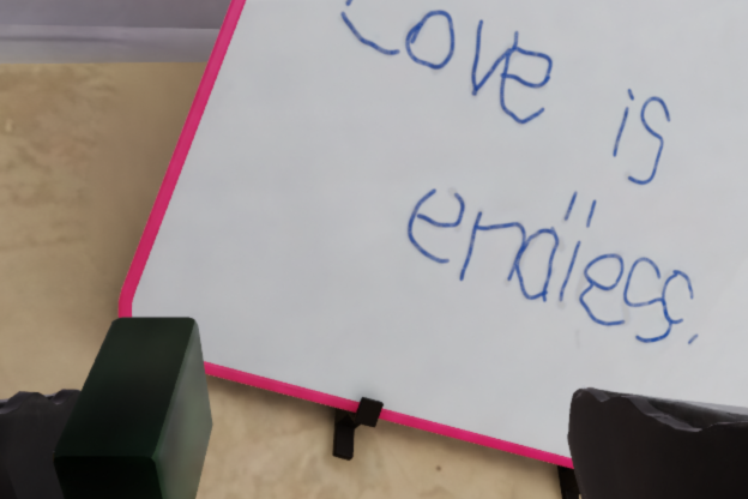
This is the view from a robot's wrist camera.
The side offset from the fingertips to the white board at (x=468, y=244) works out to six centimetres right.
The gap between the jaw tips and the black easel stand at (x=343, y=424) is about twenty-six centimetres.
In this image, the surface at (x=324, y=437) sits on the gripper's left.
